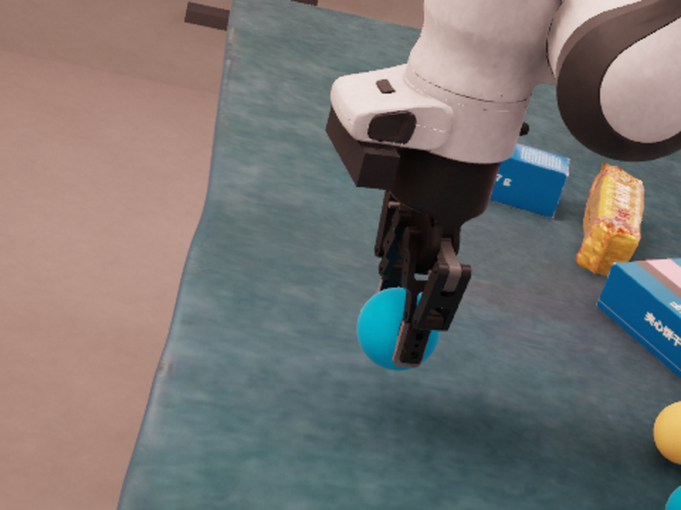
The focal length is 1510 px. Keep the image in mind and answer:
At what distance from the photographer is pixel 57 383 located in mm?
2380

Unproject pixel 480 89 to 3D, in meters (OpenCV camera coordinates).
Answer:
(0.092, -0.109, 0.995)

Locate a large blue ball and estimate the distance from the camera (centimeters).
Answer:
[382,320], 109.9 centimeters

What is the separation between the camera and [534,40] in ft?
3.248

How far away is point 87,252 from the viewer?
2.774m

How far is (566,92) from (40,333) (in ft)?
5.602

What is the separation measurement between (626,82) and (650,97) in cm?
1.7

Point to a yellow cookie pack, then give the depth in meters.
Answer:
(607,238), 1.438 meters

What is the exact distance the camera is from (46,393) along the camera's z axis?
2349 millimetres

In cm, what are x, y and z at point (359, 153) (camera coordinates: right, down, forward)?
(1.3, -6.8, 100.5)

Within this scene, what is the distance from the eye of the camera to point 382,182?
39.70 inches

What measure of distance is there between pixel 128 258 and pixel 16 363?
44.0 cm

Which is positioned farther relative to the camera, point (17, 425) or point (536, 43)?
point (17, 425)

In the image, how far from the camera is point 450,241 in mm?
1055

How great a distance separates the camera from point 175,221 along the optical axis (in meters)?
2.967

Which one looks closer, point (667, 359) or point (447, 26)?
point (447, 26)

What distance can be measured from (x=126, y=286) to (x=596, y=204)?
134.6 cm

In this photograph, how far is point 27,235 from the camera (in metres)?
2.779

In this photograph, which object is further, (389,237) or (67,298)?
(67,298)
